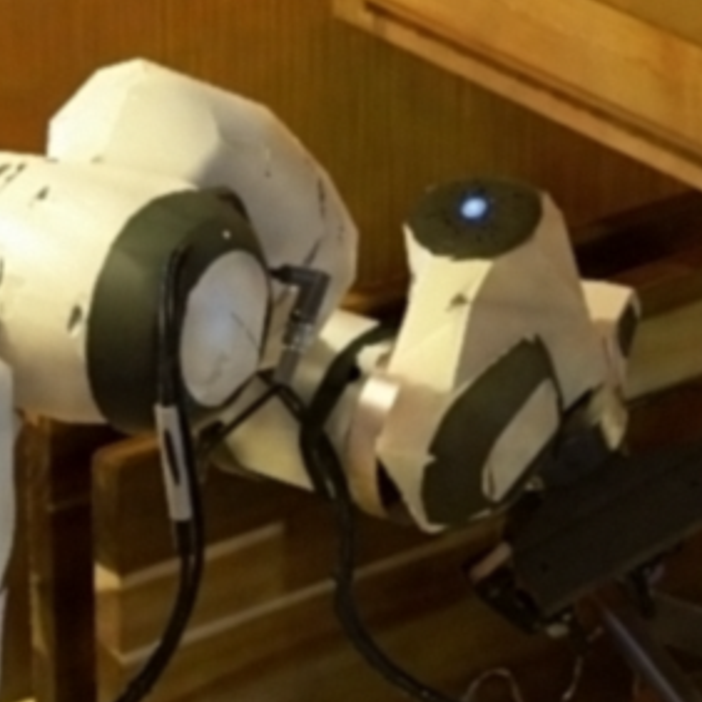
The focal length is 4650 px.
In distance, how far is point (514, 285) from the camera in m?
2.346

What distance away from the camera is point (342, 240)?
2152 mm

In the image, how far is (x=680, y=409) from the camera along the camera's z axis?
272.3 centimetres

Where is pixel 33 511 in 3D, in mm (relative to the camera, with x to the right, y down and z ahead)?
(-175, 88, 2577)

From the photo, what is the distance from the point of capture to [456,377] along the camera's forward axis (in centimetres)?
232.7

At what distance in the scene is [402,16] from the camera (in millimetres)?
2568

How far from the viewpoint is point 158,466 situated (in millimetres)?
2484

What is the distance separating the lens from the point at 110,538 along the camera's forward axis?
2491 millimetres

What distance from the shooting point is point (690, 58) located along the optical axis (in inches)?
93.76

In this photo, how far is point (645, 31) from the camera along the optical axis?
2406 millimetres

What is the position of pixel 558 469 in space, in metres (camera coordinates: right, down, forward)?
(0.109, 0.062, 2.446)
